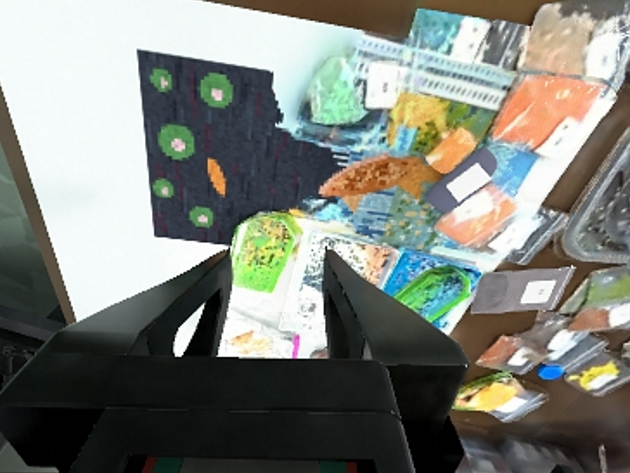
**Question:** Measure point 227,354 to the red orange packet located at 572,108, straight line. Use cm.
**Answer:** 37.1

**Question:** From the camera's point of view, is the yellow packet located at 509,406 more than 20 centimeters away?
**Answer:** Yes

**Question:** How far from the camera would you say the green tray located at 250,264 is in cm?
**Answer:** 27.3

